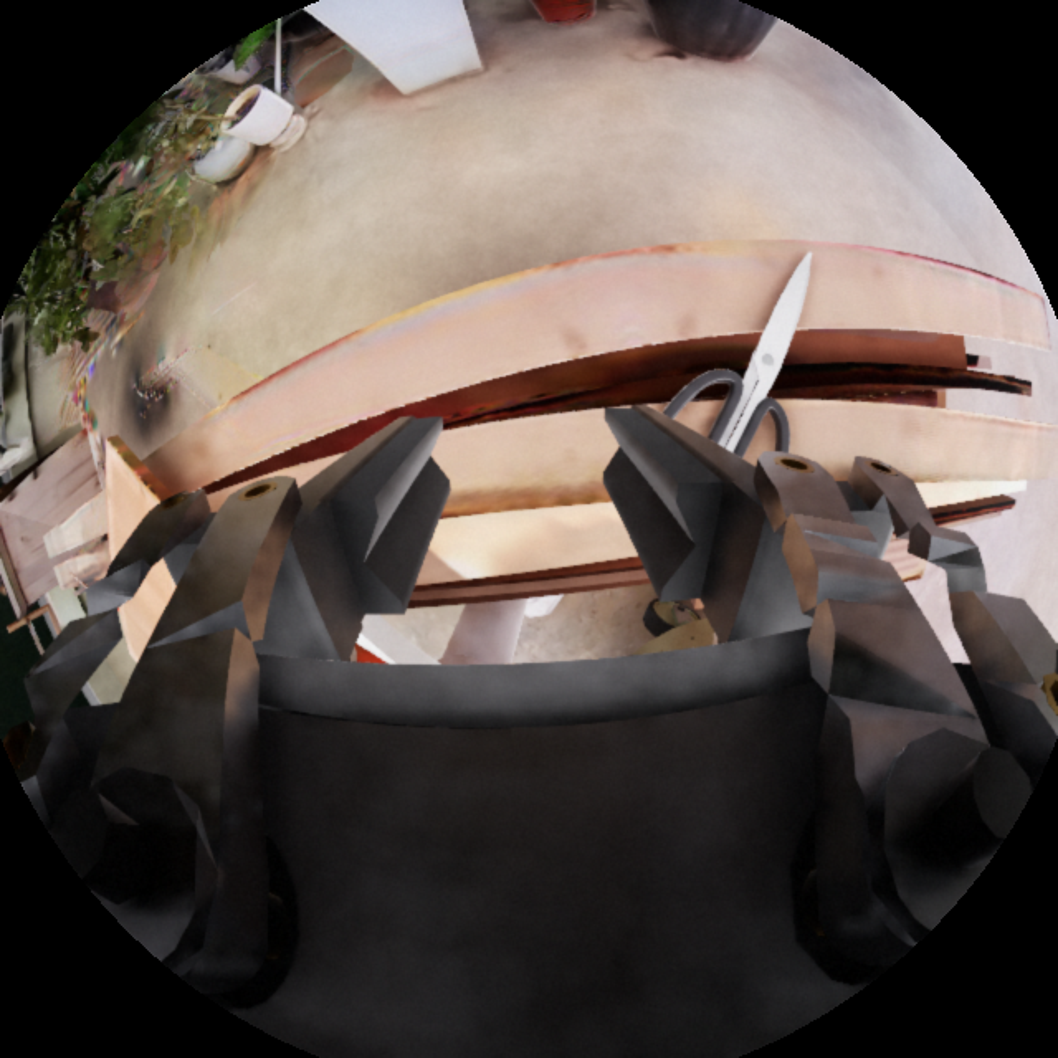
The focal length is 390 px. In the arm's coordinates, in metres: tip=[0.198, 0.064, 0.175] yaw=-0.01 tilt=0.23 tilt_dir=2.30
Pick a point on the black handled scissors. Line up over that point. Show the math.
Black handled scissors: pixel (792, 298)
Going straight down, the gripper lands at: (557, 420)
Offset right in the image ≈ 0.149 m
Offset up in the image ≈ 0.081 m
Image right, in the arm's axes = (cos(yaw), sin(yaw)) = (cos(-0.01), sin(-0.01)) = (1.000, -0.010)
Image up, in the arm's axes = (-sin(yaw), cos(yaw)) = (0.010, 1.000)
Move = offset right * image right + offset up * image up = 0.149 * (1.000, -0.010) + 0.081 * (0.010, 1.000) = (0.150, 0.080) m
New position = tip + move = (0.198, 0.064) + (0.150, 0.080) = (0.348, 0.144) m
Distance to move = sqrt(0.150^2 + 0.080^2) = 0.170 m
Already lined up (within 0.02 m)? 0.170 >= 0.02, so no
